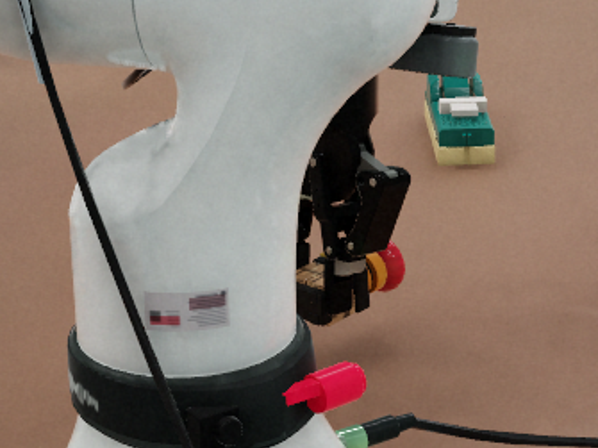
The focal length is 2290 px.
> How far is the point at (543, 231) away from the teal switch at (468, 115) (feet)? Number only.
0.6
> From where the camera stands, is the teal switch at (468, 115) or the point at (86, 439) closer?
point at (86, 439)
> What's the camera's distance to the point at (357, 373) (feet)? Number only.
3.7
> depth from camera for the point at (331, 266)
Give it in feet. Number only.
4.8
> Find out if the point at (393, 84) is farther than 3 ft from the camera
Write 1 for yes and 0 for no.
1
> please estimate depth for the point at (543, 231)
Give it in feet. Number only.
5.6
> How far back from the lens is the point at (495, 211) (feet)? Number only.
5.7
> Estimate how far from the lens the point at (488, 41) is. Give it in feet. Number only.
7.0
